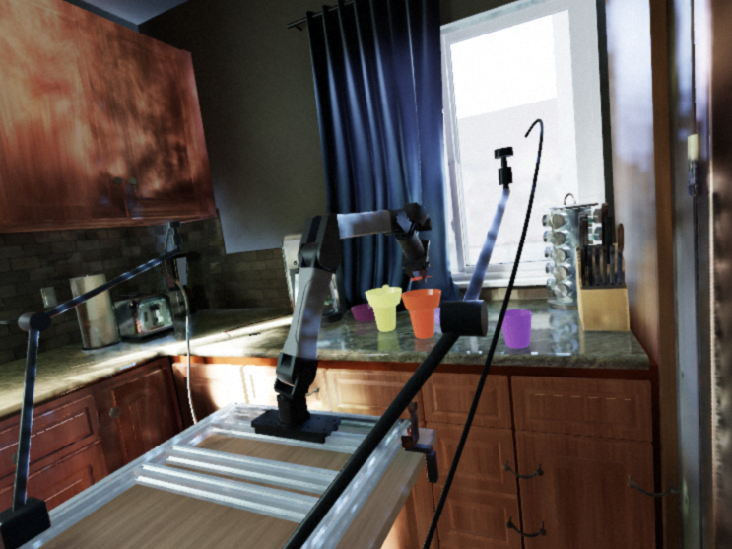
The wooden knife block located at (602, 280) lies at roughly 1.06 m from the camera.
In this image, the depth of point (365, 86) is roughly 1.61 m.
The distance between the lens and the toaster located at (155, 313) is 1.67 m.
